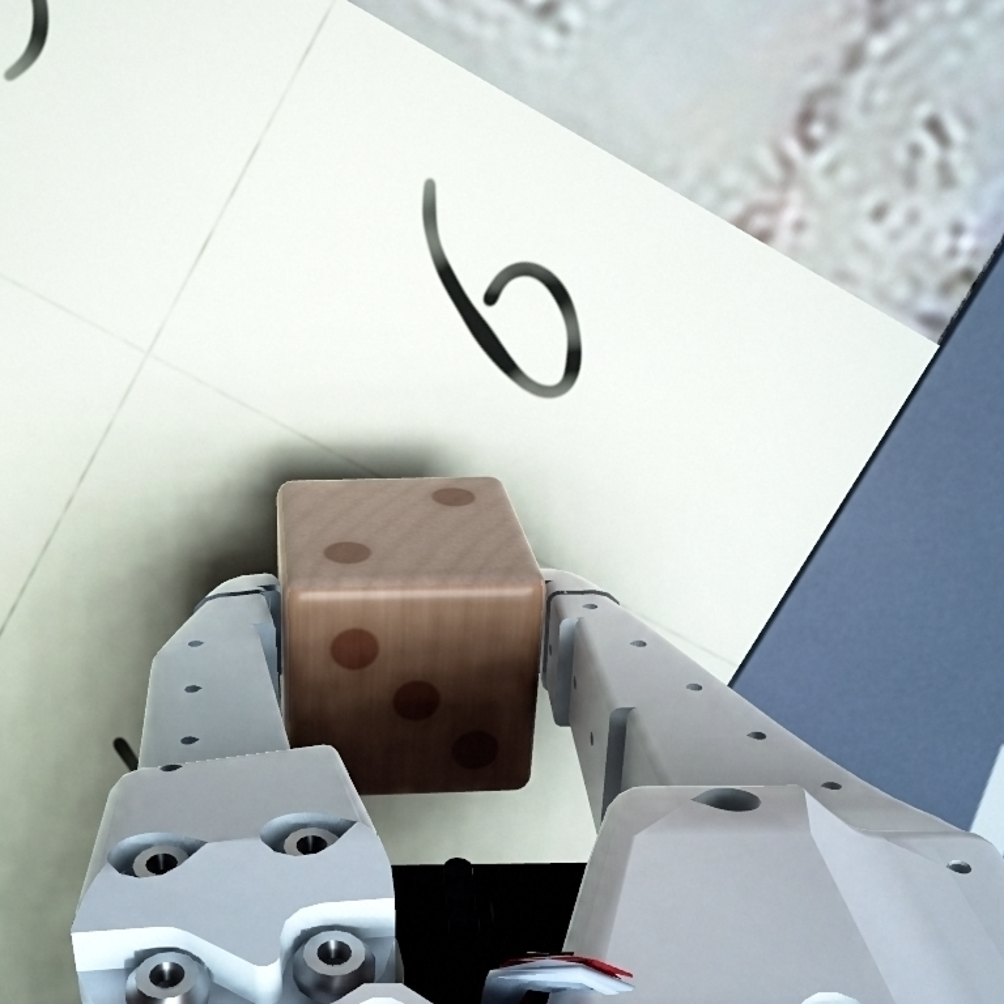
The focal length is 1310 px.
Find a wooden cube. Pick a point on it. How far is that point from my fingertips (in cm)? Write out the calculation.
Where the fingertips would meet: pixel (409, 594), depth: about 16.5 cm
Wooden cube: pixel (428, 690), depth: about 14.9 cm
Ahead = object depth - fingertip depth = 14.9 - 16.5 = -1.6 cm
Right of the fingertips: about 0.1 cm
Down from the fingertips: about 1.0 cm
Total distance = sqrt(ahead^2 + right^2 + down^2) = sqrt((-1.6)^2 + 0.1^2 + 1.0^2) = 1.9 cm
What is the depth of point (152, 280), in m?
0.19
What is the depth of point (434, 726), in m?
0.15
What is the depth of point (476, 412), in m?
0.20
